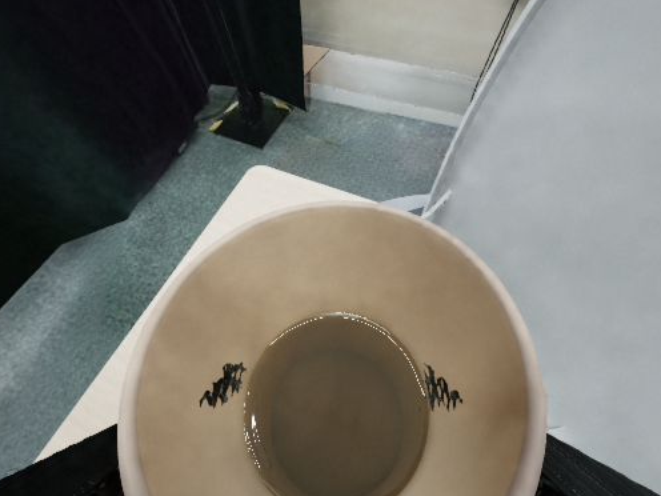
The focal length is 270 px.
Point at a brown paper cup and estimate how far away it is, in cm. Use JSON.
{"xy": [315, 435], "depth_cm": 8.3}
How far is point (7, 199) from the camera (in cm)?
95.5
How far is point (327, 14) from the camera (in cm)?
118.9
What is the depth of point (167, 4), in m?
1.245
